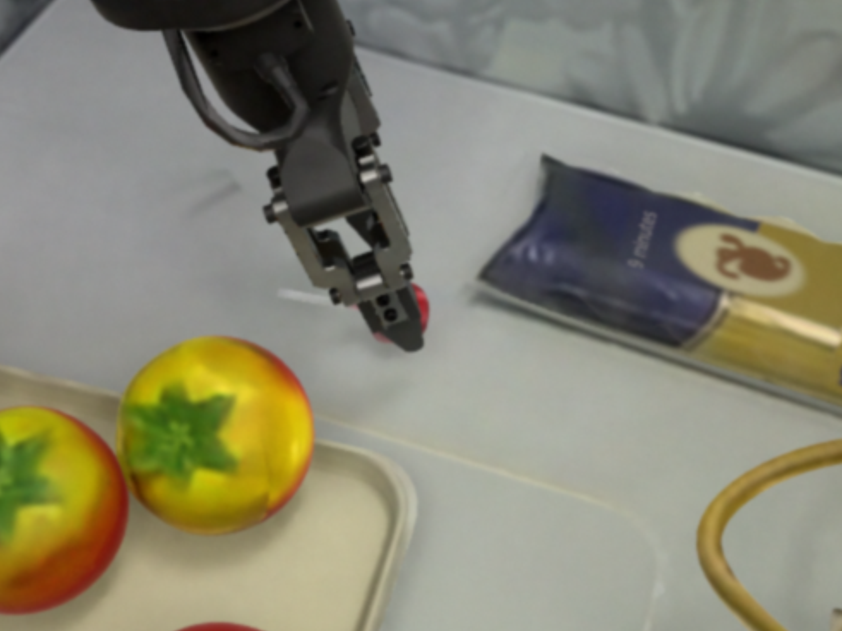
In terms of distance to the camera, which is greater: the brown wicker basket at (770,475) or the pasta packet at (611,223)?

The pasta packet.

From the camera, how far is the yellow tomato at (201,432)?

About 448 millimetres.

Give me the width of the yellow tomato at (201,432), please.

About 72 millimetres.

